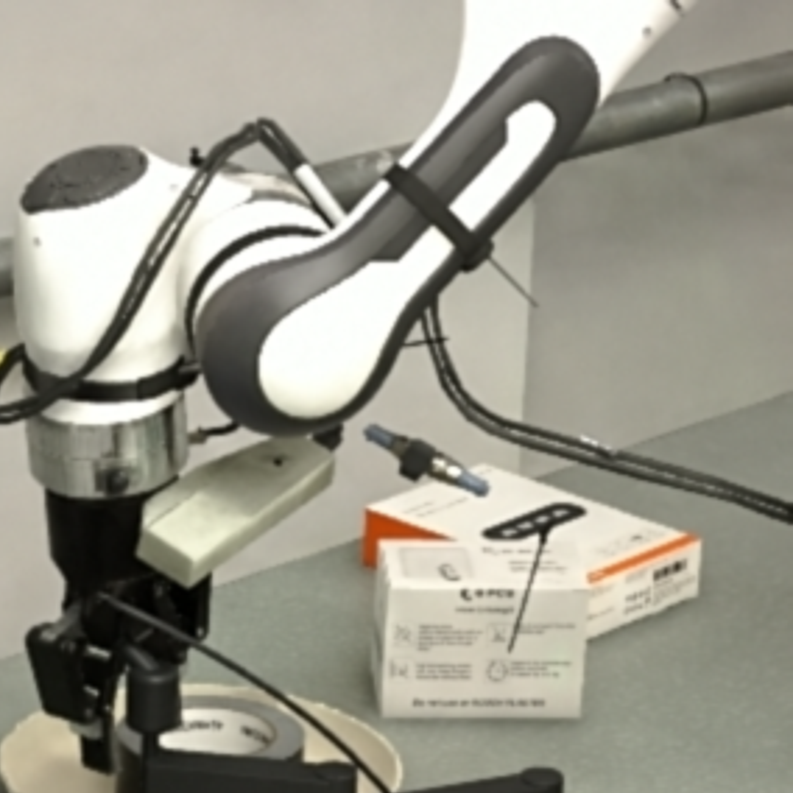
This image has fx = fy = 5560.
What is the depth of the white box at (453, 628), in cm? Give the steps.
True span ≈ 13.7 cm
Endpoints: (374, 628), (585, 628)
Apparent span = 585 − 374 = 211 px
Distance = focal length × true span / apparent span = 5560 × 13.7 / 211 = 361.0 cm
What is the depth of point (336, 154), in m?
4.155
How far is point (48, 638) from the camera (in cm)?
304.5
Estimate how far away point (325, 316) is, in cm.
289.0
